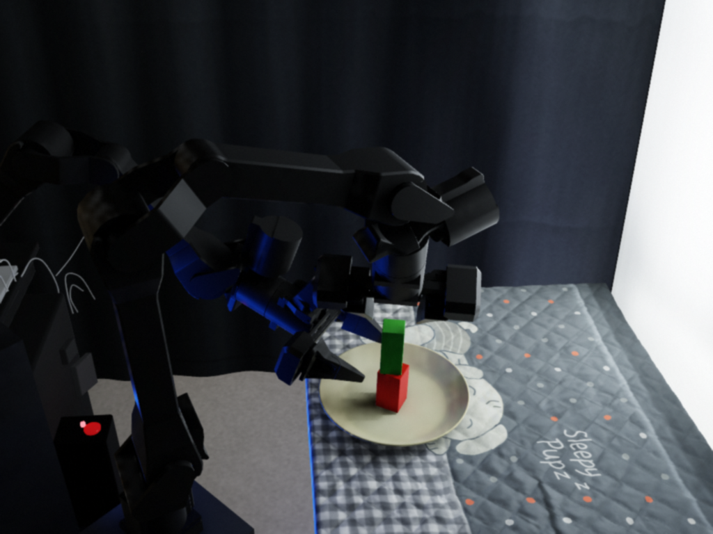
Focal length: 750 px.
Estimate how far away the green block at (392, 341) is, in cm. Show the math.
True span ≈ 7.3 cm
Edges: (390, 374), (394, 319)
Span in the image = sqrt((394 - 390)^2 + (374 - 319)^2) = 55 px
Distance from the camera = focal length * true span / span in the image = 750 * 7.3 / 55 = 99.5 cm
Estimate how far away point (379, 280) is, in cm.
78.4
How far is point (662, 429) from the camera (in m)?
0.96
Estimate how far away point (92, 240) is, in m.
0.58
